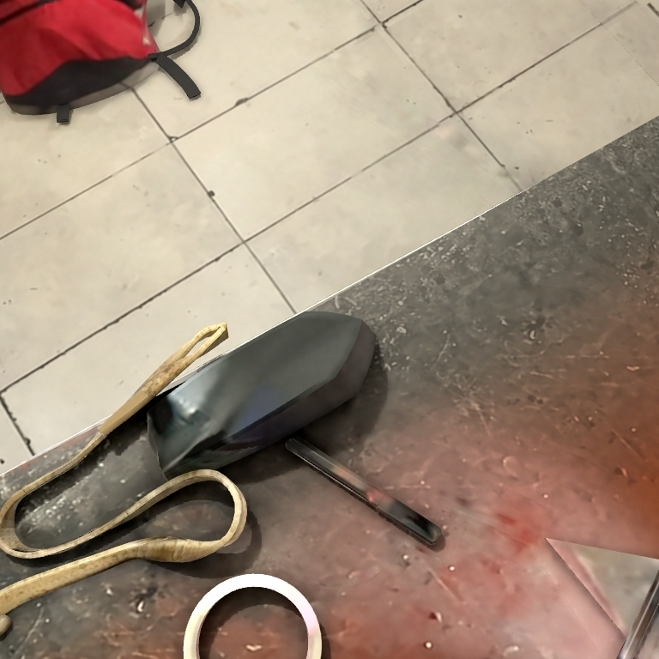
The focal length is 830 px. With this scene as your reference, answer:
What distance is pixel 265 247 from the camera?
6.070ft

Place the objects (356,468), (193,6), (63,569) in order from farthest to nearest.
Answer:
(193,6) → (356,468) → (63,569)

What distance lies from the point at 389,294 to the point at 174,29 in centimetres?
158.8

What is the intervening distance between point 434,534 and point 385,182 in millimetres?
1408

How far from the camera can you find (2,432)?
5.551ft

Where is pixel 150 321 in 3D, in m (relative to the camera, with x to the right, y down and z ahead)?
(-0.385, -0.018, 1.783)

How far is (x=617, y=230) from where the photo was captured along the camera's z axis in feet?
2.275

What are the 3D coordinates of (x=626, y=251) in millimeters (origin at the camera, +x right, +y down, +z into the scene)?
(247, -65, 688)

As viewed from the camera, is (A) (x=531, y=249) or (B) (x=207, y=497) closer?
(B) (x=207, y=497)

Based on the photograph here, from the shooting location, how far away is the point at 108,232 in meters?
1.845

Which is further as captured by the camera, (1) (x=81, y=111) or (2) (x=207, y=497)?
(1) (x=81, y=111)

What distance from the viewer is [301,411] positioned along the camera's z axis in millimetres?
592

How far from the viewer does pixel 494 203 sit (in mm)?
1912

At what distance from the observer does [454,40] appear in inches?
80.68

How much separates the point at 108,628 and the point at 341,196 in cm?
143.1

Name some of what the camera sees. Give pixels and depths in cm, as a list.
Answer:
- long beige cord [106, 562]: 58.3 cm
- white tape roll [296, 600]: 57.0 cm
- black marker pen [324, 462]: 60.9 cm

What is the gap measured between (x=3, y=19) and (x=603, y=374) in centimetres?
157.5

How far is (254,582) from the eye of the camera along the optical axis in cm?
57.2
